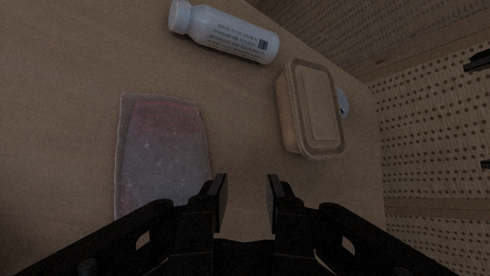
To center on the white bottle at pixel 228,38, the arm must translate left.
The white bottle at pixel 228,38 appears at a camera distance of 32.2 cm.
In the camera picture, the vertical way to aim at the white bottle at pixel 228,38 is up.
The separation between the fingertips and the point at 0,46 measures 27.3 cm.
